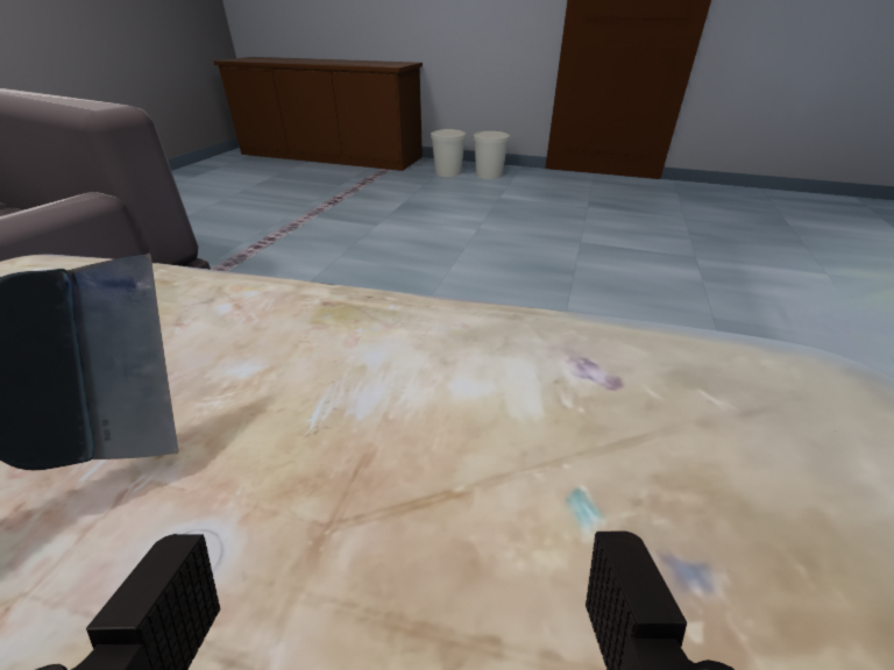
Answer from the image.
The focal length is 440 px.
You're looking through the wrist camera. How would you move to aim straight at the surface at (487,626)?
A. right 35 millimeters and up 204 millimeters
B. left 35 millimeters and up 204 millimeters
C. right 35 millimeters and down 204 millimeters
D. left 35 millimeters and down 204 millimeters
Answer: C.
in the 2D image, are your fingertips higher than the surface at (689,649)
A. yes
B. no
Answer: A.
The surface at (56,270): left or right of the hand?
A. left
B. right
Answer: A.
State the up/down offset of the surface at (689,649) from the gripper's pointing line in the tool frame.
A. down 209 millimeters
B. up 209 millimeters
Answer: A.
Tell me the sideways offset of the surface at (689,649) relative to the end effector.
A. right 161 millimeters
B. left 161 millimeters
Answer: A.
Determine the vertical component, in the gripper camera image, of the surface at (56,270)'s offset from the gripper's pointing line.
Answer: up 10 millimeters
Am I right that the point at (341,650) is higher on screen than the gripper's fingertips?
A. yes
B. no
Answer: B.
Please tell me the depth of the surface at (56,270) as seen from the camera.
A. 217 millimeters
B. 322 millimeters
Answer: B.
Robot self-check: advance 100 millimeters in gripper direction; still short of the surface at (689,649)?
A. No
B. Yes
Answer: B.
